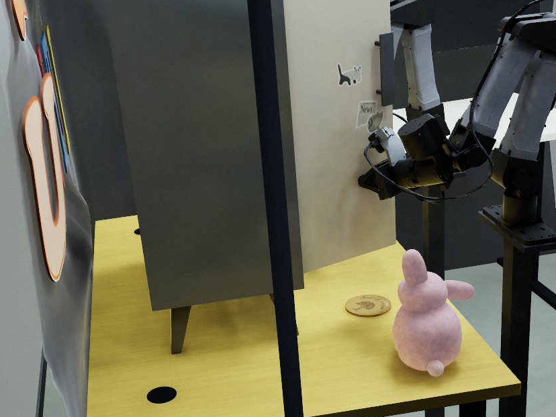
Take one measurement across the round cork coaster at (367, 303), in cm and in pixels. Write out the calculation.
Physical size ≈ 10.2 cm
Edge pixels: (345, 306), (391, 306)
Apparent size = 391 - 345 = 46 px
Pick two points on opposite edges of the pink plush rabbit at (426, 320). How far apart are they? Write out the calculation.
Physical size ≈ 18.0 cm
Edge pixels: (414, 368), (438, 276)
Apparent size = √((438 - 414)² + (368 - 276)²) = 95 px
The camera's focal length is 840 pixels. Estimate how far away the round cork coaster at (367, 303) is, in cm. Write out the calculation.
Distance = focal length · physical size / apparent size = 840 · 10.2 / 46 = 186.3 cm
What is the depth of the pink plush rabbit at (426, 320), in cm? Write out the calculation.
Distance = focal length · physical size / apparent size = 840 · 18.0 / 95 = 159.2 cm
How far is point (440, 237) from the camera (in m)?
2.134
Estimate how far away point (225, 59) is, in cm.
152.3
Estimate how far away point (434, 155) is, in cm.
154.5
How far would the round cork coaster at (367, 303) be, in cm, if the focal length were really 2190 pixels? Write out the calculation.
Distance = focal length · physical size / apparent size = 2190 · 10.2 / 46 = 485.6 cm
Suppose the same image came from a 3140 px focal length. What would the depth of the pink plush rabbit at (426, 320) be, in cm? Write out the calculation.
Distance = focal length · physical size / apparent size = 3140 · 18.0 / 95 = 594.9 cm
